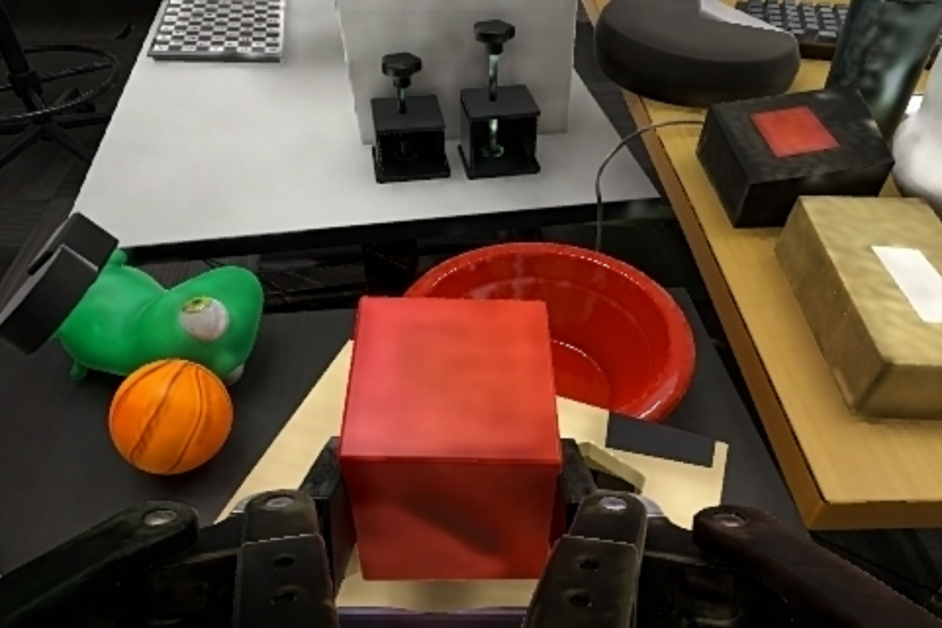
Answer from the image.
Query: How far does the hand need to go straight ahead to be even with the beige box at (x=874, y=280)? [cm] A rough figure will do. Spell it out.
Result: Twenty-six centimetres.
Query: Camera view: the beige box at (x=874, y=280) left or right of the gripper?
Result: Right.
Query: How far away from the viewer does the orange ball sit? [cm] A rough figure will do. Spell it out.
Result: Thirty-six centimetres.
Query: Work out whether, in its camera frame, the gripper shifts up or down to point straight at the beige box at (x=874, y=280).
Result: Up.
